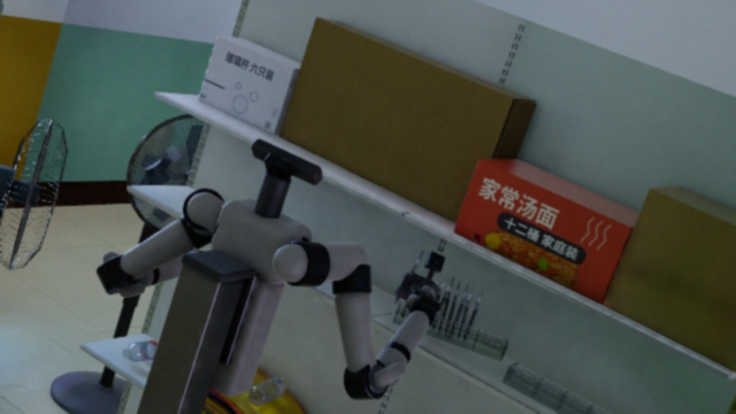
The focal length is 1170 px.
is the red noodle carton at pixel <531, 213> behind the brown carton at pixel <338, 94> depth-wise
no

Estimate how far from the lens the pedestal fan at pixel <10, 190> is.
about 3.3m

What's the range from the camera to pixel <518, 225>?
about 2.9m

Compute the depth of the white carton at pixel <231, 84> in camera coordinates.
about 3.4m

